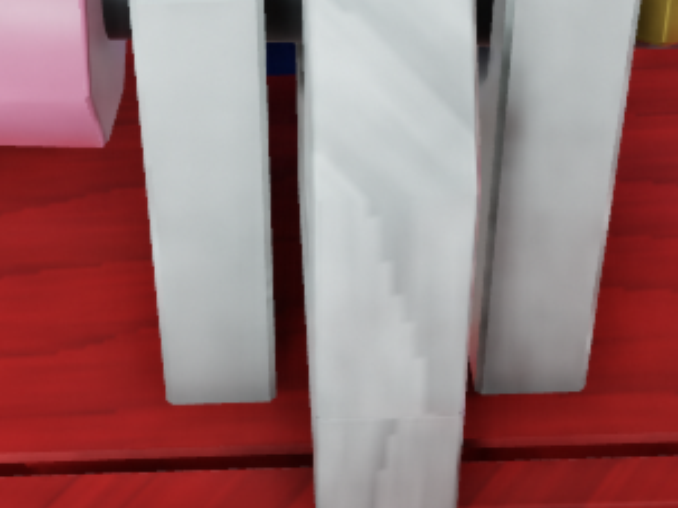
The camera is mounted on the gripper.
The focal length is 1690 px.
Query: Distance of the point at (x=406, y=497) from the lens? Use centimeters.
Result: 7.1 centimeters
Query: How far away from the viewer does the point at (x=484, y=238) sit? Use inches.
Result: 2.8 inches
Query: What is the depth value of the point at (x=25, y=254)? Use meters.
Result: 0.084 meters
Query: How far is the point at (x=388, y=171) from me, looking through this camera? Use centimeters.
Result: 6.0 centimeters
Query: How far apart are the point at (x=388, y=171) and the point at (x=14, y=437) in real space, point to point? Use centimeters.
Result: 2.4 centimeters
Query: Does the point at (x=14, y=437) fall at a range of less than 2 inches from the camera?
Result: no
